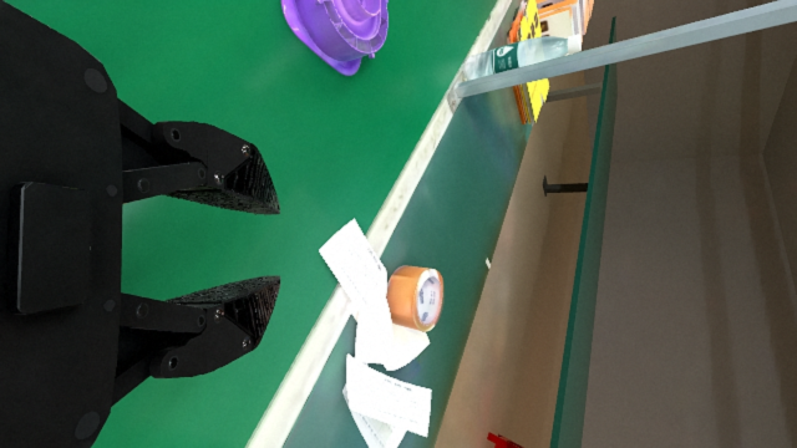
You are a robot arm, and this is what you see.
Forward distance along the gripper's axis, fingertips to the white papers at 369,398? 26.0 centimeters
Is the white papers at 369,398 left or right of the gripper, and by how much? Right 1.3 centimeters
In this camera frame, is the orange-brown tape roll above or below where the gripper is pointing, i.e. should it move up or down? Down
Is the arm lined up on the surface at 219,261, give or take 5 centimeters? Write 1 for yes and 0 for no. 0
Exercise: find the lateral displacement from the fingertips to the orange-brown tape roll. Right 6.3 centimeters
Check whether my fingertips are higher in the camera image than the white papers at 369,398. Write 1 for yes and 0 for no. 1
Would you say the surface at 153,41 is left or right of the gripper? Left
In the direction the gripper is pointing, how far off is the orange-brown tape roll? 32.4 centimeters
